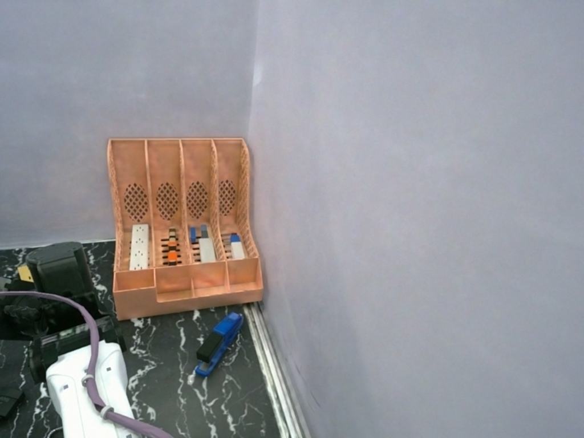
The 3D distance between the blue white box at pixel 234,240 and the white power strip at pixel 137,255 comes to 249 millimetres.
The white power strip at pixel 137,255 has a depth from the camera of 954 millimetres.
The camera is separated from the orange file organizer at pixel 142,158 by 954 millimetres.
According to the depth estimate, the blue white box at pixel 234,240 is 1052 millimetres from the camera.
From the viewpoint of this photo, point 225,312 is 892 millimetres away.
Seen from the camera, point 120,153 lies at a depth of 928 millimetres.
